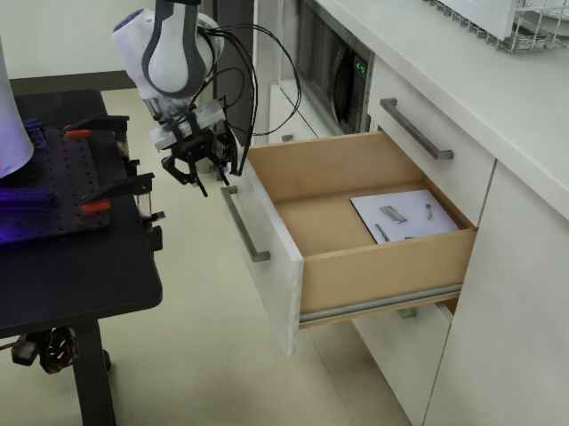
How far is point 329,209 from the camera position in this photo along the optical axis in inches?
57.44

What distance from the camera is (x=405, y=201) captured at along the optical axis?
1.489 metres

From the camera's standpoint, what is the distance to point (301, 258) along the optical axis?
40.35 inches

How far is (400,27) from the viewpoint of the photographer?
4.404ft

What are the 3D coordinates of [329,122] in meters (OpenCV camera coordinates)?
(0.130, -0.260, 1.880)

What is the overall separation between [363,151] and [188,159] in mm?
442

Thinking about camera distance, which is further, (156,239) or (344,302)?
(344,302)

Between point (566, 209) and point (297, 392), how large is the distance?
939mm

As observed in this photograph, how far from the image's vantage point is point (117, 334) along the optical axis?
5.708 feet

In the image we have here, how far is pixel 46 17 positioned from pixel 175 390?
1.835m

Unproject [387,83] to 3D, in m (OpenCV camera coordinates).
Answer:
(0.213, -0.268, 1.349)

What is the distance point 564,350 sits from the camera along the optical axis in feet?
3.097

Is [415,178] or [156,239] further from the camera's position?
[415,178]

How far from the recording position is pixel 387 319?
1509 millimetres

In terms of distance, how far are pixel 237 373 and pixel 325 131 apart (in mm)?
702

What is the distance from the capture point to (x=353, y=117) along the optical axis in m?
1.679

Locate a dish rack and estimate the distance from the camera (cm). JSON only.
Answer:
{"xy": [493, 11], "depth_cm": 120.9}

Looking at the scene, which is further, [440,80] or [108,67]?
[108,67]
